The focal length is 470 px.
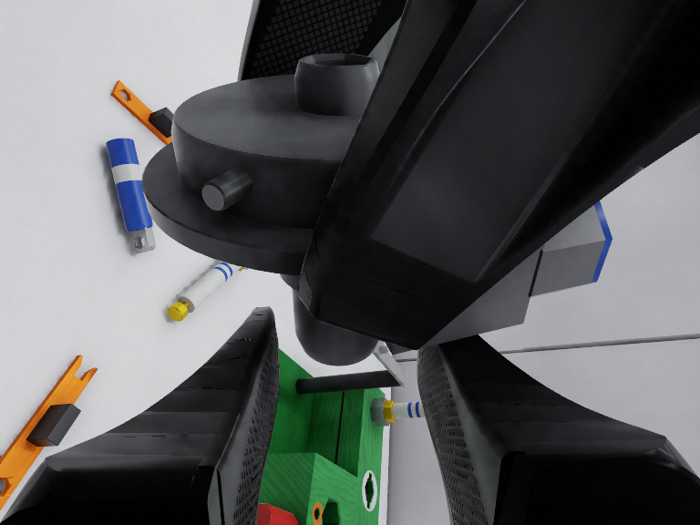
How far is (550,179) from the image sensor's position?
0.061 meters

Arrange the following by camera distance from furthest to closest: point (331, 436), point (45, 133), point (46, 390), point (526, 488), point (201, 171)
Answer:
point (331, 436) → point (45, 133) → point (46, 390) → point (201, 171) → point (526, 488)

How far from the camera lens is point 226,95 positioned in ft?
0.332

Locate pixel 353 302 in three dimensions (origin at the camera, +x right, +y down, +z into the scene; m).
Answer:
(0.000, 0.005, 0.063)

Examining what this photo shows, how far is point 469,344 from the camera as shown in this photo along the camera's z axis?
0.311ft

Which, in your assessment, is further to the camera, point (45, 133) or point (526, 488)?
point (45, 133)

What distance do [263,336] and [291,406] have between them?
1.055ft

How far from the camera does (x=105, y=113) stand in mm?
294

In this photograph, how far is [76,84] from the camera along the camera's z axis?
0.914 ft

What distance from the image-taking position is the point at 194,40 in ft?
1.283

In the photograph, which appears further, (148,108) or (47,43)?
(148,108)

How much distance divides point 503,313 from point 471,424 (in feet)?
0.097

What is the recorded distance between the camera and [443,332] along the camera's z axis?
0.299ft

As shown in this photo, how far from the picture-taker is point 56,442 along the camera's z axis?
21.3 cm

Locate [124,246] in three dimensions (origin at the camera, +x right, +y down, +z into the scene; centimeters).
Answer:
(-13.9, -1.0, 28.9)

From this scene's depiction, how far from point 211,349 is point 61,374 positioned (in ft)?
0.371

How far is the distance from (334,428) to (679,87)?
1.302 feet
